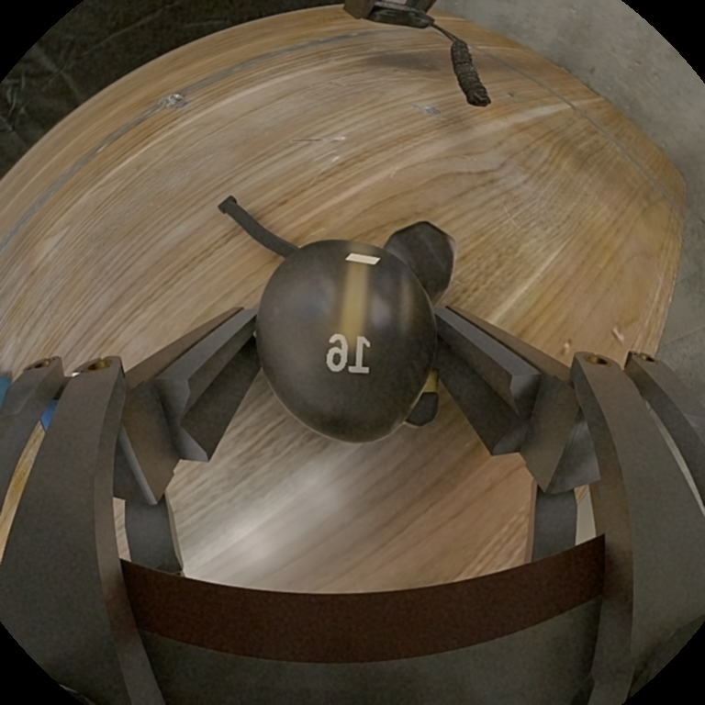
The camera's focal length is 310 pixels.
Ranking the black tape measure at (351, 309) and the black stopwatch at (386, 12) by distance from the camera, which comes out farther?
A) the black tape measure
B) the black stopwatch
B
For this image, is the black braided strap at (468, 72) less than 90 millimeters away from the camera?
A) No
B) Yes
A
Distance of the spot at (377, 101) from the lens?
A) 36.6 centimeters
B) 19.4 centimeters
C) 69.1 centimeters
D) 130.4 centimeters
B
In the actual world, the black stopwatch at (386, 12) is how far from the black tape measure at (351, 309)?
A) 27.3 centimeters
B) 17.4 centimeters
A
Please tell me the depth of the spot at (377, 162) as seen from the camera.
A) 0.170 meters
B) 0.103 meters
A
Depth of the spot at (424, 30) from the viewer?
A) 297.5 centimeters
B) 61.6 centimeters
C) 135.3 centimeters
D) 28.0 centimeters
D
